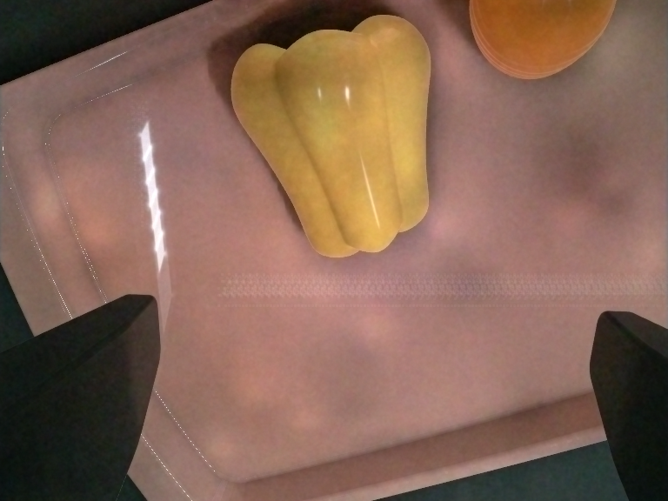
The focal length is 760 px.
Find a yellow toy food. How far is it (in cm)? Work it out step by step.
Location: (371, 118)
Edge pixels: (319, 29), (371, 252)
Apparent span = √((371 - 319)² + (252 - 29)²) = 229 px
Real span ≈ 5.5 cm
Distance = focal length · real span / apparent span = 760 · 5.5 / 229 = 18.3 cm
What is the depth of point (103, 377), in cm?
8.7
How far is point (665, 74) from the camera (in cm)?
18.8
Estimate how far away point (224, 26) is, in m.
0.178
